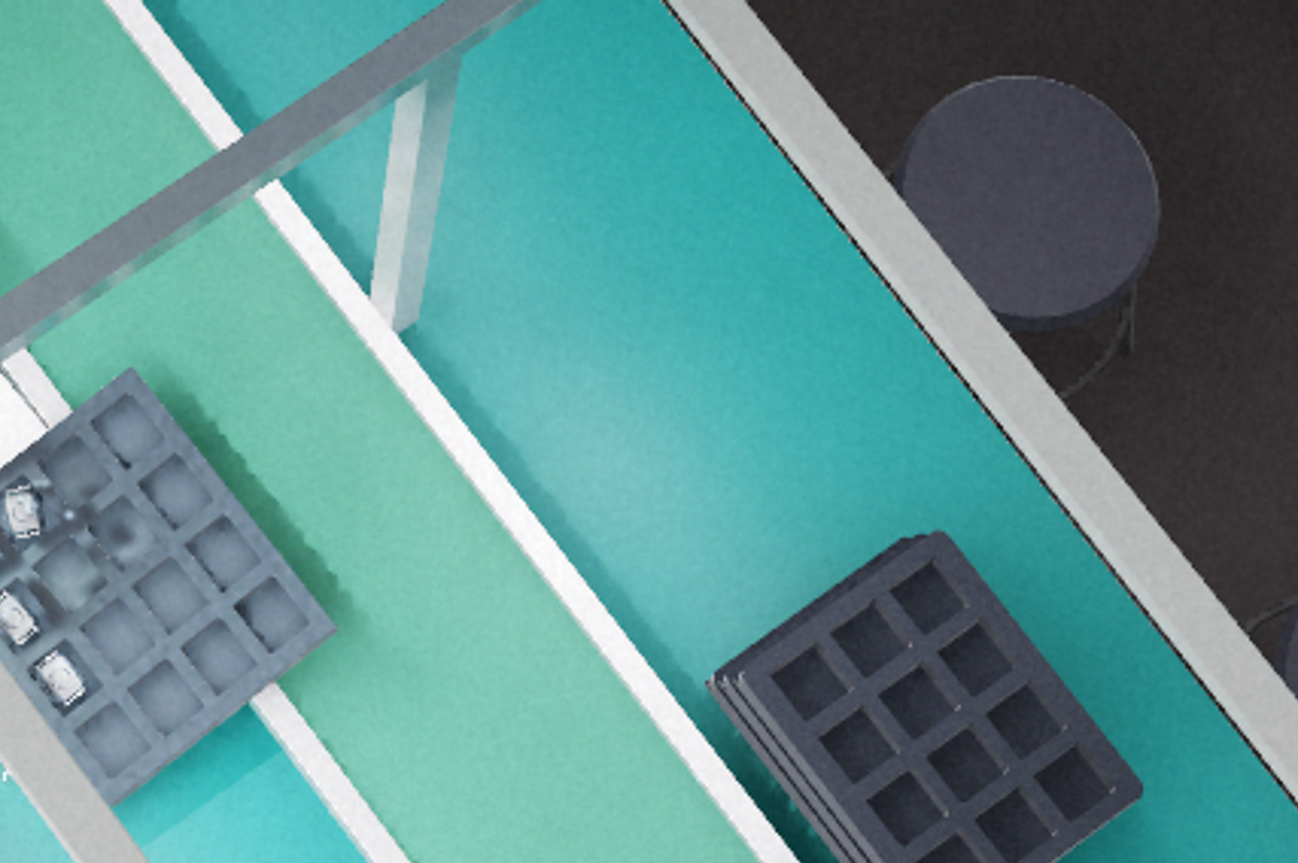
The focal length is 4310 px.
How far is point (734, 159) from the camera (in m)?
4.721
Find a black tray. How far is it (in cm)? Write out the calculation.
Location: (132, 560)
Edges: (18, 455), (225, 719)
Span in the image = √((225 - 18)² + (719 - 455)²) = 335 px
Real span ≈ 35.7 cm
Depth = focal length · real span / span in the image = 4310 · 35.7 / 335 = 459.3 cm
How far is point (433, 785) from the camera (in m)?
4.509
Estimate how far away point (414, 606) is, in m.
4.553
